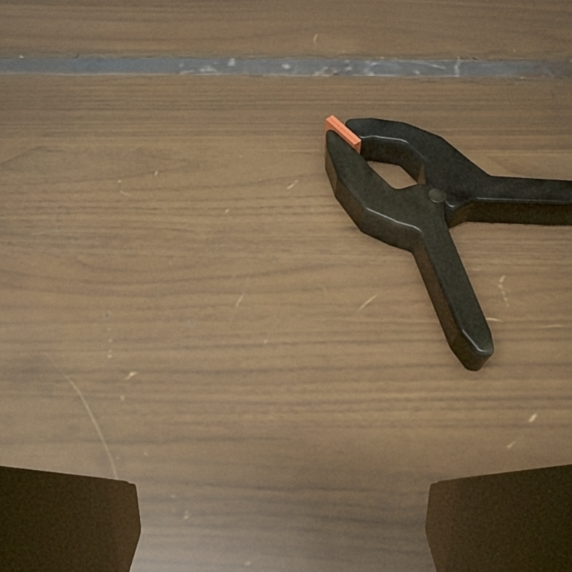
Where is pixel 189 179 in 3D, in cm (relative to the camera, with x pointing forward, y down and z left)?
(35.3, -6.4, 5.8)

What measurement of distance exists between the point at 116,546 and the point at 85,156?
31.0 centimetres

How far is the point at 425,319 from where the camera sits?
30.5 cm

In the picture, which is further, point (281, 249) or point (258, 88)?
point (258, 88)

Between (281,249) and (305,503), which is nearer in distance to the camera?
(305,503)

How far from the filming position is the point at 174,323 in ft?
1.003

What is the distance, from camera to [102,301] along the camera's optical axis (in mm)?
313

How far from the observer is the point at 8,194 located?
0.349 m

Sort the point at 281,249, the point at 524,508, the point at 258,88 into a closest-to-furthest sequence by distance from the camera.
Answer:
the point at 524,508 → the point at 281,249 → the point at 258,88

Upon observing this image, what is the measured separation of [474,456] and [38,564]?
237mm

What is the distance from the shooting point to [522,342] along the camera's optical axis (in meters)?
0.298

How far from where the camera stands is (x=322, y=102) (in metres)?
0.384

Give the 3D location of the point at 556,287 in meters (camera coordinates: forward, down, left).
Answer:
(0.314, 0.001, -0.145)

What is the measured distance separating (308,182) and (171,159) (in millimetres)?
86

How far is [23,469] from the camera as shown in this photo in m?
0.067

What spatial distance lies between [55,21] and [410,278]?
322 millimetres

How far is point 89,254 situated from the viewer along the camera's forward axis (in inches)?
12.89

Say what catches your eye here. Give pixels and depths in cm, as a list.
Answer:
- big clip [425, 214]: 31.0 cm
